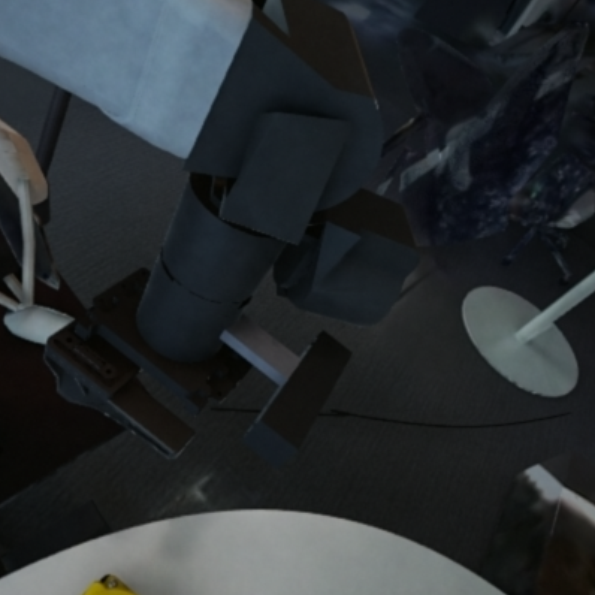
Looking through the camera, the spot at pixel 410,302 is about 2.15 m away.
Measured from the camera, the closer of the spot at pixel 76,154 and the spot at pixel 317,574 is the spot at pixel 317,574.
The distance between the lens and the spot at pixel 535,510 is 1.44 m.
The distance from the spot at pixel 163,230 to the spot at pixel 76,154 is 0.52 m.
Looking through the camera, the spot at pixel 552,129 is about 1.78 m away.
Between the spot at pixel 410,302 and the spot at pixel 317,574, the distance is 1.79 m.
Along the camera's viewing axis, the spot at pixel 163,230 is 1.85 m out.
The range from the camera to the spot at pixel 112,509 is 1.14 m.
